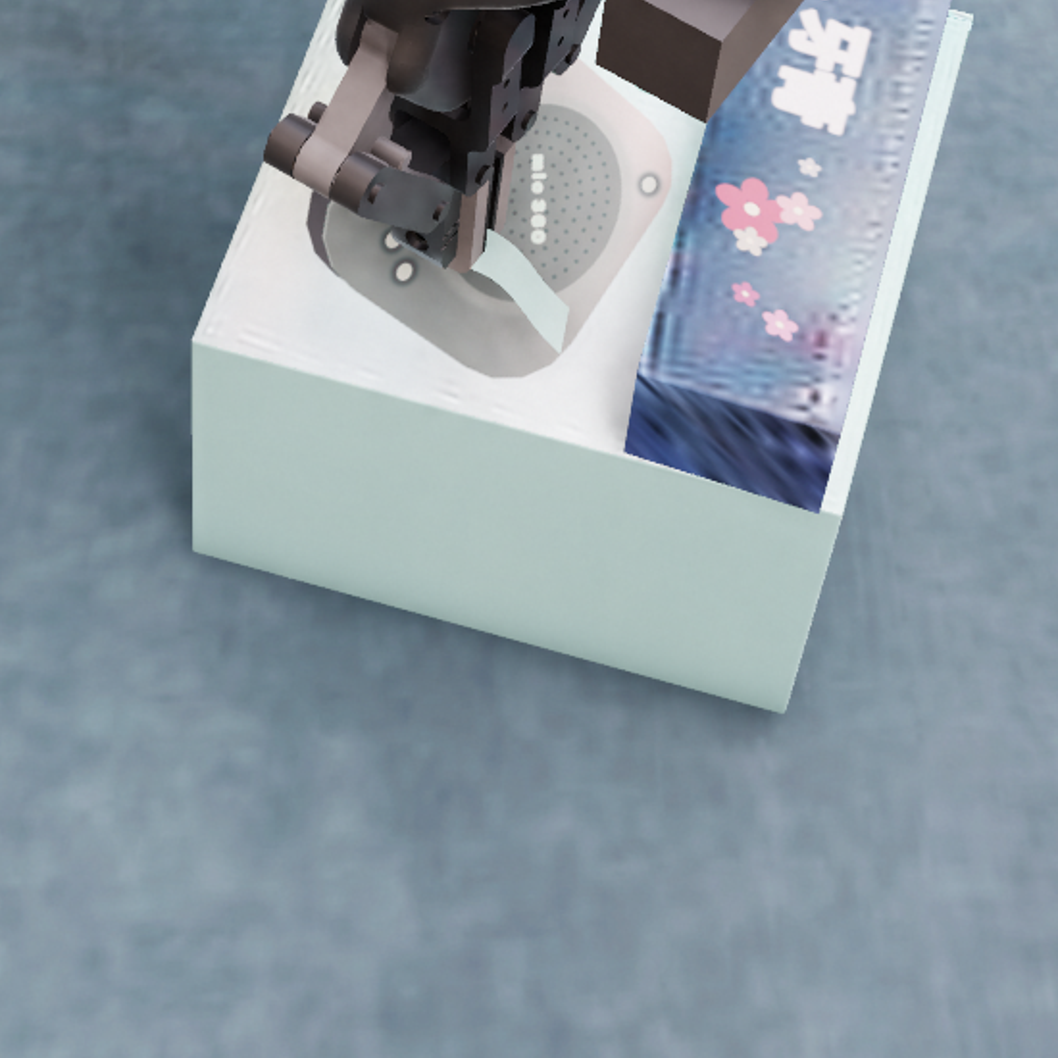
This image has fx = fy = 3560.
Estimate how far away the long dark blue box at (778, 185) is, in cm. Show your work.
Physical size: about 4.9 cm
Opposite edges: (694, 164), (896, 215)
Size in the image = sqrt((896 - 694)^2 + (215 - 164)^2) = 208 px
Depth = focal length * physical size / size in the image = 3560 * 4.9 / 208 = 83.9 cm
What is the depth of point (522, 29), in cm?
74.9
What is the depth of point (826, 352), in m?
0.820
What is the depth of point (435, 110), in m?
0.767
